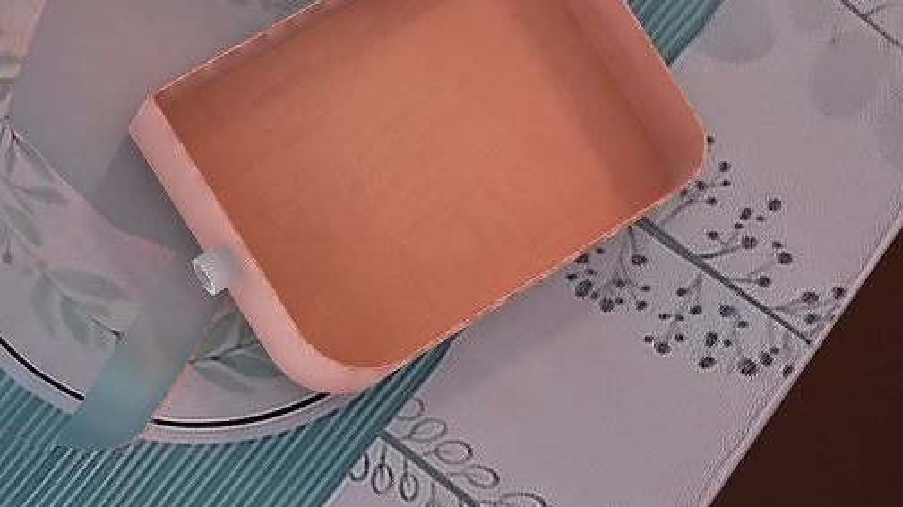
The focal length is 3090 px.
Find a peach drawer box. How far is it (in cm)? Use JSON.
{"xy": [439, 119], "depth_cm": 121.8}
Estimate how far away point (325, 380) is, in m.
1.161
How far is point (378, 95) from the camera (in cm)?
121.3
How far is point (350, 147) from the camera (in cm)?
120.5
